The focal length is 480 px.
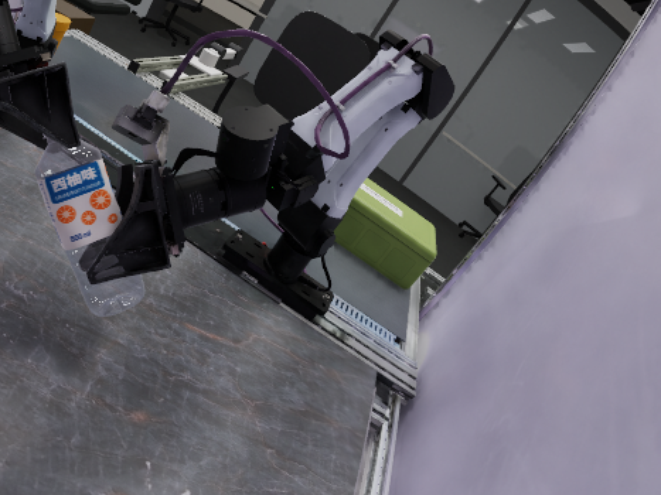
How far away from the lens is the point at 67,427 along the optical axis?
0.391 meters

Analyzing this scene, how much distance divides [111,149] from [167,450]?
598 millimetres

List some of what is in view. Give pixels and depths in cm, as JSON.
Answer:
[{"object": "clear bottle", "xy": [94, 207], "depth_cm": 40.4}]

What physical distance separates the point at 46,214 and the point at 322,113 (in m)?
0.403

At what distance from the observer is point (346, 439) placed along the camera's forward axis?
2.004 ft

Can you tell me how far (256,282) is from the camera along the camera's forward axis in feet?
2.493

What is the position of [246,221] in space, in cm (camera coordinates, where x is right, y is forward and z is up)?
(-15.8, 90.9, 5.0)

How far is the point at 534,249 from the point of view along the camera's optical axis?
0.741m

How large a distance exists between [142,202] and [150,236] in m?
0.039

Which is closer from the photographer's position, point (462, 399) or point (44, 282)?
point (44, 282)

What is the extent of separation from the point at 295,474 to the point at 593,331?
37.0cm

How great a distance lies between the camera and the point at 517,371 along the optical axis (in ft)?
1.864

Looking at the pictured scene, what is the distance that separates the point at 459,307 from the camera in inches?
35.13

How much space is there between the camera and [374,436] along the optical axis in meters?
0.704

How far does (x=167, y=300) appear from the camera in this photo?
2.024 feet

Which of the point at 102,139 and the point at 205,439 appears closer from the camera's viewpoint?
the point at 205,439

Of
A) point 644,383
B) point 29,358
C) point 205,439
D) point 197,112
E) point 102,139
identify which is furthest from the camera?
point 197,112

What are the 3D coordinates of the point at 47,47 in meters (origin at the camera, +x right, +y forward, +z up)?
(-0.488, 0.695, 0.356)
